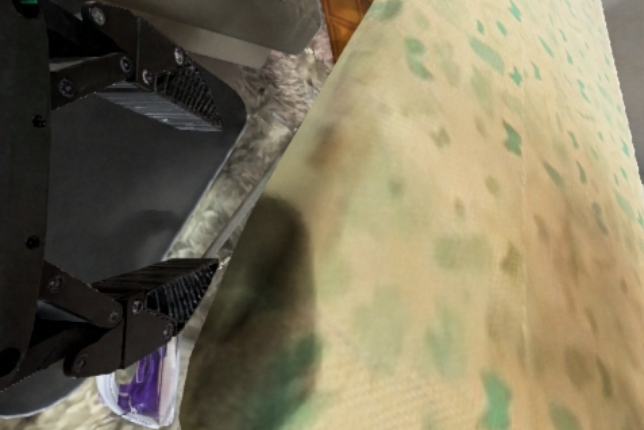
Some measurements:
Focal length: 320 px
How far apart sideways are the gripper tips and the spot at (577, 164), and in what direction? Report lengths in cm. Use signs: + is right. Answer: 21.8
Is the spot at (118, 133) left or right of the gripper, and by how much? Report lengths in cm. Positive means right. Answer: -28.8
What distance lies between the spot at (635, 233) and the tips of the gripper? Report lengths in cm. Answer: 27.5
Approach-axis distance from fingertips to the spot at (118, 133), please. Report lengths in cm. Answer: 28.6
